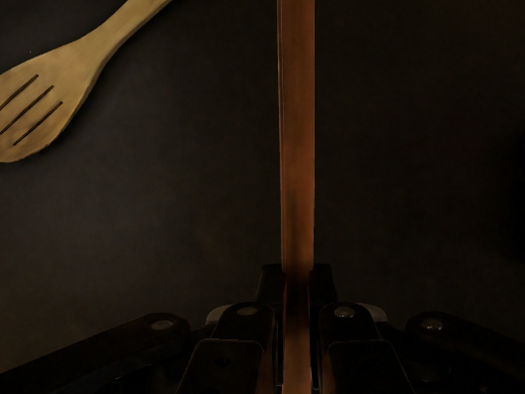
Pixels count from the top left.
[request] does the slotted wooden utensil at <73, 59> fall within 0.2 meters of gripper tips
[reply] Nope.
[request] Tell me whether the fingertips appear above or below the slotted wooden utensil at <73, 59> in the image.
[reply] Below.
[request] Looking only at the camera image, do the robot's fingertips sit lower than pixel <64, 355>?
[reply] Nope.
